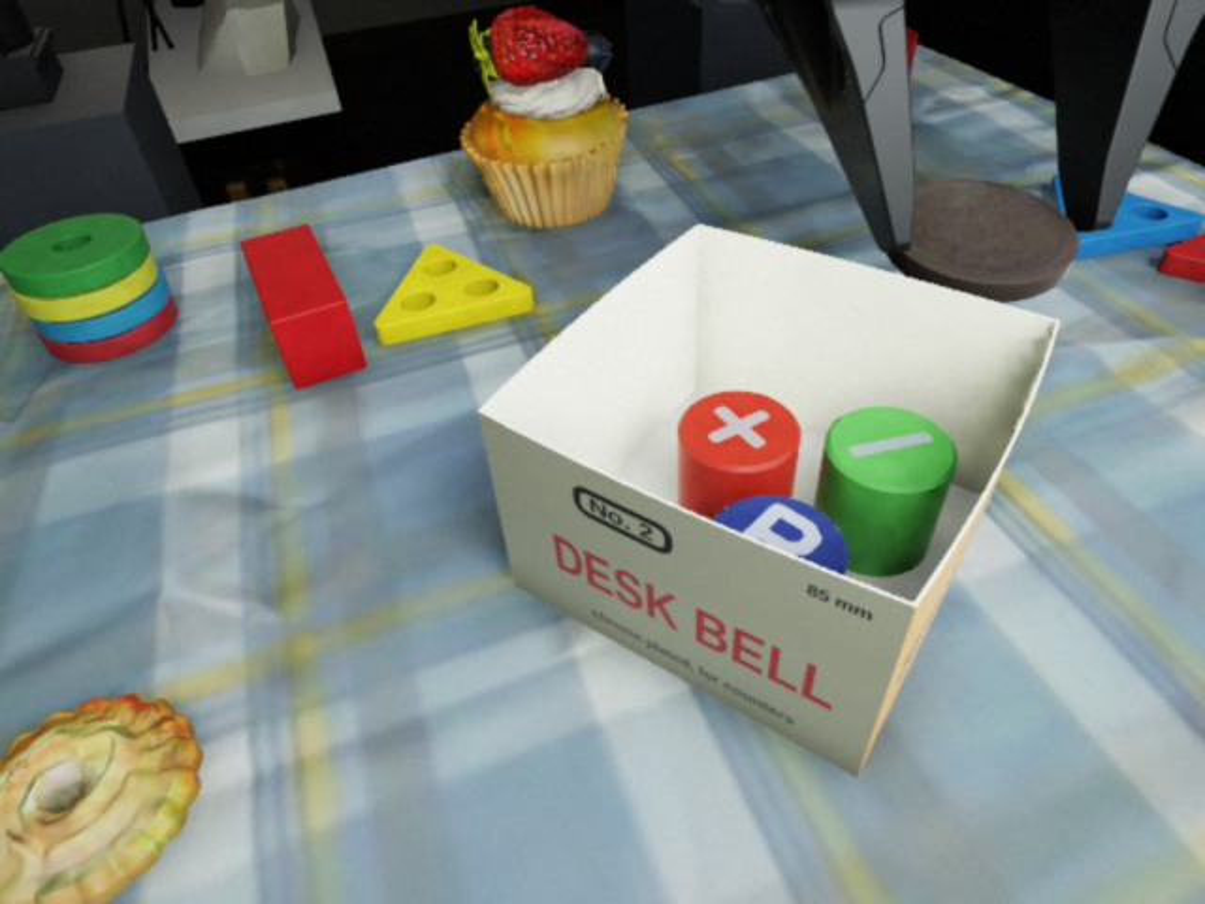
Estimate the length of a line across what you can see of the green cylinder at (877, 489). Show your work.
Physical size ≈ 3.9 cm
Edges: (851, 571), (905, 408)
Size in the image = √((905 − 851)² + (571 − 408)²) = 172 px
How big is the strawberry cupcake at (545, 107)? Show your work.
Physical size ≈ 7.4 cm
Edges: (535, 227), (553, 17)
Size in the image = √((553 − 535)² + (227 − 17)²) = 211 px
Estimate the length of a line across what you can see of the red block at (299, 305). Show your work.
Physical size ≈ 2.4 cm
Edges: (265, 318), (342, 290)
Size in the image = √((342 − 265)² + (318 − 290)²) = 82 px
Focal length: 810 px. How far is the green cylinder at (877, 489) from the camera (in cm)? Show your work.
Distance from the camera = focal length × physical size / size in the image = 810 × 3.9 / 172 = 18.4 cm
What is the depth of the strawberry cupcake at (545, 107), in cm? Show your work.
Distance from the camera = focal length × physical size / size in the image = 810 × 7.4 / 211 = 28.4 cm
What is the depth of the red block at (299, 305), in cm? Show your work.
Distance from the camera = focal length × physical size / size in the image = 810 × 2.4 / 82 = 23.7 cm
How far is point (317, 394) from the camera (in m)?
0.257
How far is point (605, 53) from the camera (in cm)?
30.1
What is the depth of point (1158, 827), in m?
0.149
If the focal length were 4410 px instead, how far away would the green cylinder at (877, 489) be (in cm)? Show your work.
Distance from the camera = focal length × physical size / size in the image = 4410 × 3.9 / 172 = 100.0 cm
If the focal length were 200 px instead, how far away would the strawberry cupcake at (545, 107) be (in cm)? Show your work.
Distance from the camera = focal length × physical size / size in the image = 200 × 7.4 / 211 = 7.0 cm
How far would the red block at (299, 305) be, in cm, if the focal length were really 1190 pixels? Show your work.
Distance from the camera = focal length × physical size / size in the image = 1190 × 2.4 / 82 = 34.8 cm
